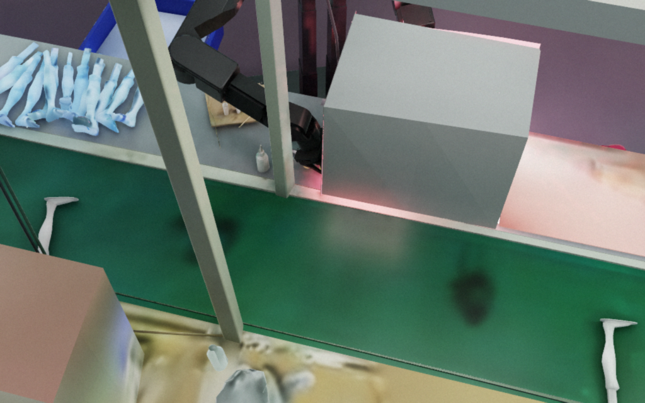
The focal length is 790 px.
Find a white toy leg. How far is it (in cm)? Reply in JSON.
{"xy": [44, 234], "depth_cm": 196.8}
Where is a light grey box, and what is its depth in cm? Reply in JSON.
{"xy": [382, 142], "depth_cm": 181.5}
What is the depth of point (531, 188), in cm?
207.1
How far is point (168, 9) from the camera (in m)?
2.80
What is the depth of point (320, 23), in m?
3.57
